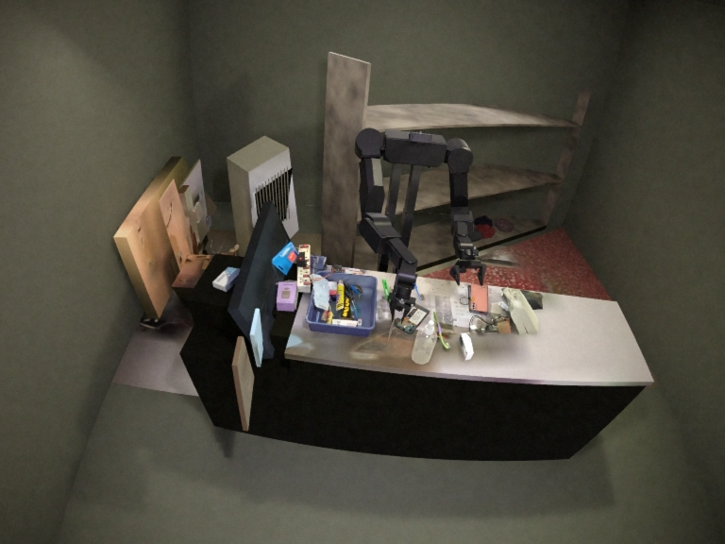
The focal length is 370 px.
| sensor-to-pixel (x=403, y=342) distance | 1.37 m |
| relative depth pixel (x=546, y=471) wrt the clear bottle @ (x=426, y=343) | 0.51 m |
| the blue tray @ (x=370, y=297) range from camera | 1.54 m |
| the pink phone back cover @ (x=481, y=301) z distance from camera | 1.56 m |
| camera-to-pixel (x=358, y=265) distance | 2.91 m |
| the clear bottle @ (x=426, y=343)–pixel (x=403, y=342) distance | 0.17 m |
